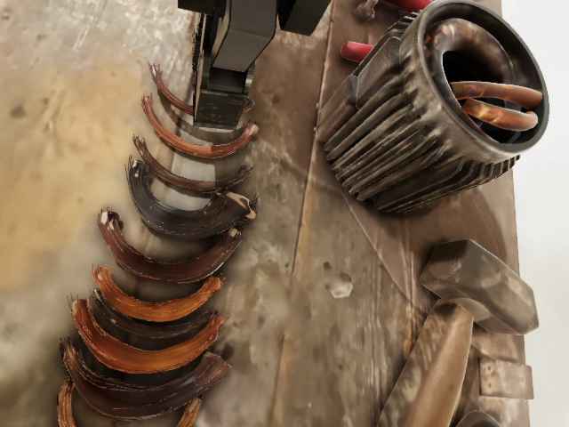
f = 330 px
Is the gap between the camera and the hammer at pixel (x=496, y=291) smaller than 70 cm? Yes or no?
yes
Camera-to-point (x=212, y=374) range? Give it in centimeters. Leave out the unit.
21.9
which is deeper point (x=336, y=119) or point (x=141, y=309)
point (x=336, y=119)
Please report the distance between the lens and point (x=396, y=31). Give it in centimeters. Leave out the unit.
22.6
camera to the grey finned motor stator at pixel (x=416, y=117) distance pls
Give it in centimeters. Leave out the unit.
20.9
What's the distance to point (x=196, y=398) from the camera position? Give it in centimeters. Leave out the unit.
21.8
